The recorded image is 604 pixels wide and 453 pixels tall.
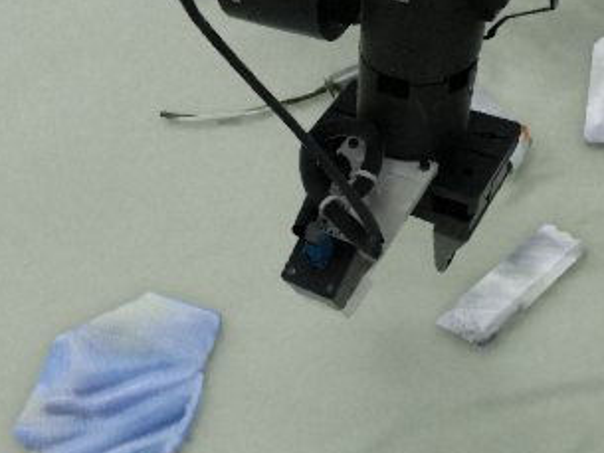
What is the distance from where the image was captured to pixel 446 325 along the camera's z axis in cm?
52.0

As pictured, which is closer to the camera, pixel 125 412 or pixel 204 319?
pixel 125 412

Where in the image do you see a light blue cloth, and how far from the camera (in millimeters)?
(98, 424), 476 millimeters

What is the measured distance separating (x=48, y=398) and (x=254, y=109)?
341mm

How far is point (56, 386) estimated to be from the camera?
0.484m

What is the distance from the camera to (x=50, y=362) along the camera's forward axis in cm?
51.1

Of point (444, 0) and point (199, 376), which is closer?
point (444, 0)

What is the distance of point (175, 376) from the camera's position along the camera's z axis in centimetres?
50.0

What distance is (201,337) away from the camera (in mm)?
520

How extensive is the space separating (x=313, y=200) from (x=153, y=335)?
0.215m

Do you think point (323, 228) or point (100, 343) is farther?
point (100, 343)

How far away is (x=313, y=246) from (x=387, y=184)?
0.213ft

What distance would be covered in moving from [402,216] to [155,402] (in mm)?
218

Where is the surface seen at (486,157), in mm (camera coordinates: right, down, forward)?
(94, -35, 408)

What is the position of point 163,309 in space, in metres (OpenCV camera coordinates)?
(-0.103, 0.062, 0.539)

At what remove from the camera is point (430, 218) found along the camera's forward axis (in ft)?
1.347

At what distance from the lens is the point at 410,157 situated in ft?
1.299

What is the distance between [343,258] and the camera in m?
0.363
